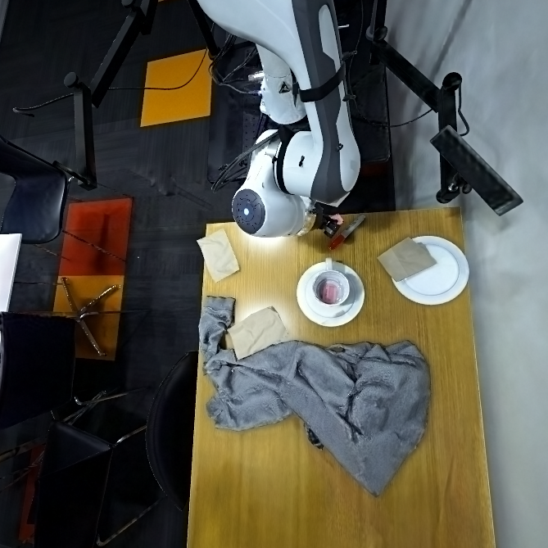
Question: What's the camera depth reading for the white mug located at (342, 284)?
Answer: Around 0.675 metres

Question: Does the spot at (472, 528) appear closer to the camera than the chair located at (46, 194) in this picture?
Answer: Yes

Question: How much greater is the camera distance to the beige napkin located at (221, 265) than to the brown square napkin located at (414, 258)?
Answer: Around 0.113 metres

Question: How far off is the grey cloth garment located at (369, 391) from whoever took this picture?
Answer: Around 0.578 metres

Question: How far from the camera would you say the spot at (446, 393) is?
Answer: Around 0.636 metres

